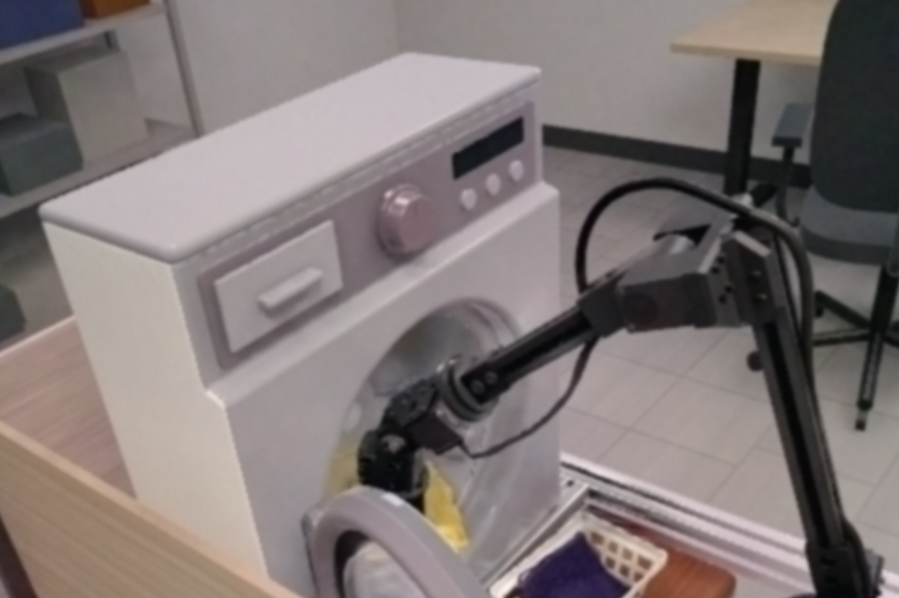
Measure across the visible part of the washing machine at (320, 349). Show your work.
Real size: about 39.5 cm
Edges: (116, 434), (558, 250)
Size in pixels = sqrt((558 - 116)^2 + (434 - 250)^2) = 479 px
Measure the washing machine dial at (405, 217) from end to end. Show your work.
Real size: about 4.8 cm
Edges: (405, 183), (405, 253)
Size in pixels = 253 - 183 = 70 px
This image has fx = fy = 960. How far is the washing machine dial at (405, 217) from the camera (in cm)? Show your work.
Depth = focal length * real size / size in pixels = 960 * 4.8 / 70 = 65.8 cm
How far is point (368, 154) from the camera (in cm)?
63.6
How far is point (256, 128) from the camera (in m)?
0.703
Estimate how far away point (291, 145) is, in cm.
66.4
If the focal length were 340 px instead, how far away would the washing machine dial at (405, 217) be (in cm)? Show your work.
Depth = focal length * real size / size in pixels = 340 * 4.8 / 70 = 23.3 cm
